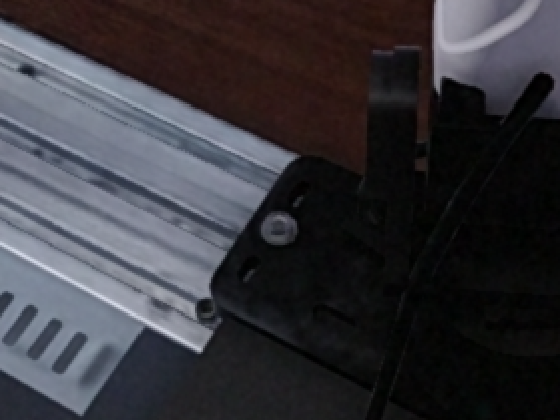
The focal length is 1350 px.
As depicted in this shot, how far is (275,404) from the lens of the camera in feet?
1.473

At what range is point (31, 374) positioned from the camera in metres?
0.480

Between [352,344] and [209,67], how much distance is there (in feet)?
0.491

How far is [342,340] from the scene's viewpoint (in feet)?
1.489

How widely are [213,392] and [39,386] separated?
6.8cm

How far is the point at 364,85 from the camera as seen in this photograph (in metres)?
0.538

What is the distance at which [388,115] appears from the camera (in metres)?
0.360

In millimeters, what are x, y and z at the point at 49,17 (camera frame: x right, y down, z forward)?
(-98, -82, 566)

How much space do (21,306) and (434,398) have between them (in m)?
0.159

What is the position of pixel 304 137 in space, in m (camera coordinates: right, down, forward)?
(0.009, -0.028, 0.527)

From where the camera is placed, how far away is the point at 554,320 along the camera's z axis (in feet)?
1.260

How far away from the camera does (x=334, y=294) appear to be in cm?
46.3

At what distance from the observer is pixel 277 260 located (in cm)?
47.1

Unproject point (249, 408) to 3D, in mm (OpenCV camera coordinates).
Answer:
(-10, 66, 449)

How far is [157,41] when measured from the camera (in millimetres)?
556

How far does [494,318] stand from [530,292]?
0.045 feet
